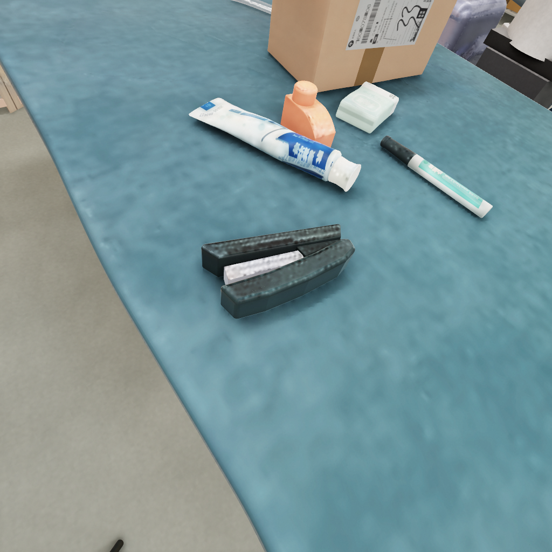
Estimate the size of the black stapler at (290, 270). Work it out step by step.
Real size ≈ 10.1 cm
Edge pixels: (224, 281), (348, 262)
Size in the image = √((348 − 224)² + (281 − 262)²) = 125 px
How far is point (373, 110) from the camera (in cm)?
41.6
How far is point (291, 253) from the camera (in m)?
0.270
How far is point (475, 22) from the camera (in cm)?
76.2
